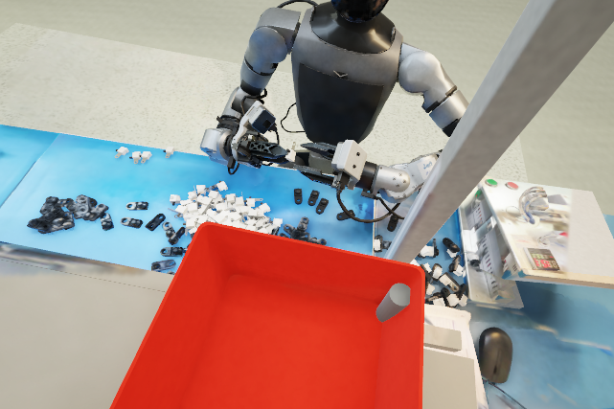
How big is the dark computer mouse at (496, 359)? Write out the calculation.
Physical size ≈ 9.6 cm
Opposite edges: (496, 327), (496, 382)
Size in pixels = 382 − 327 = 55 px
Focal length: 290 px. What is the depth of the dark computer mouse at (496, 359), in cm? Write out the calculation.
Distance = focal length × physical size ÷ size in pixels = 290 × 9.6 ÷ 55 = 50.6 cm
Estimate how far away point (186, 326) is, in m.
0.285
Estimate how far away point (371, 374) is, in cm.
32.4
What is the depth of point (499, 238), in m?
0.547
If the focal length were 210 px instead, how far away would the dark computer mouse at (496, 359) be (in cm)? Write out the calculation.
Distance = focal length × physical size ÷ size in pixels = 210 × 9.6 ÷ 55 = 36.7 cm
